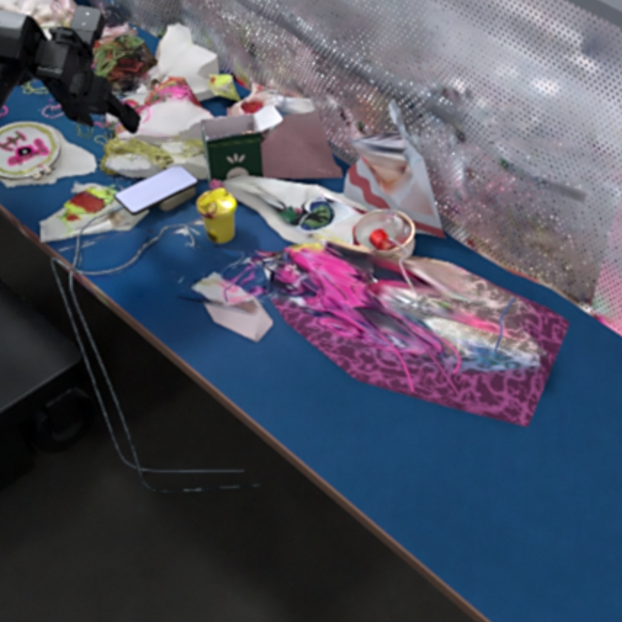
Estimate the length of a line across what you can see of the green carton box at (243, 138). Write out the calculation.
True size ≈ 12.3 cm
Endpoints: (240, 115), (248, 176)
Size in pixels = √((248 - 240)² + (176 - 115)²) = 62 px
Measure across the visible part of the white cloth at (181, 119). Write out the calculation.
True size ≈ 12.3 cm
Endpoints: (164, 151), (191, 102)
Size in pixels = √((191 - 164)² + (151 - 102)²) = 56 px
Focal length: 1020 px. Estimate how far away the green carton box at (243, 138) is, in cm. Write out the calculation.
Distance from the camera = focal length × true size / size in pixels = 1020 × 12.3 / 62 = 202.4 cm
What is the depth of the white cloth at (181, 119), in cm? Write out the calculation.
Distance from the camera = focal length × true size / size in pixels = 1020 × 12.3 / 56 = 224.0 cm
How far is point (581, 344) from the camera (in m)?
1.91
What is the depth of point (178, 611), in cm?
229.7
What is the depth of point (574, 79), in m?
1.65
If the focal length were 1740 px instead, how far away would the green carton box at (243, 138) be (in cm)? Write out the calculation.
Distance from the camera = focal length × true size / size in pixels = 1740 × 12.3 / 62 = 345.2 cm
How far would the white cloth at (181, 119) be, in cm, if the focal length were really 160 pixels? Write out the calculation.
Distance from the camera = focal length × true size / size in pixels = 160 × 12.3 / 56 = 35.1 cm
